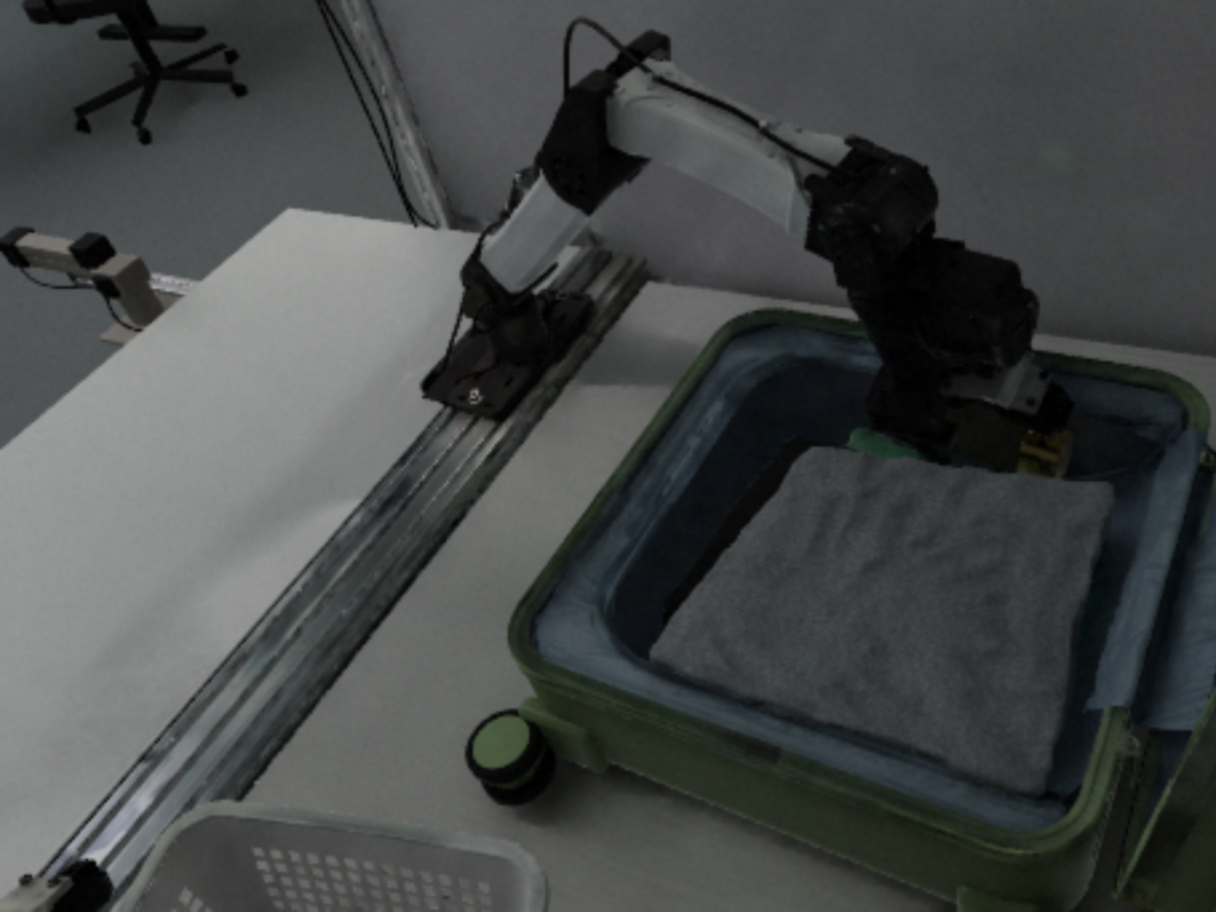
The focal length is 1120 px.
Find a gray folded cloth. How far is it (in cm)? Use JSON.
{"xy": [966, 571], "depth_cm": 76.0}
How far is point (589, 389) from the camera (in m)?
1.18
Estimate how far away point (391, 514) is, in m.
1.08
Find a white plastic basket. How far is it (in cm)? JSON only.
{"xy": [217, 875], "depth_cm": 74.2}
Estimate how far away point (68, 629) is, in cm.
104.3
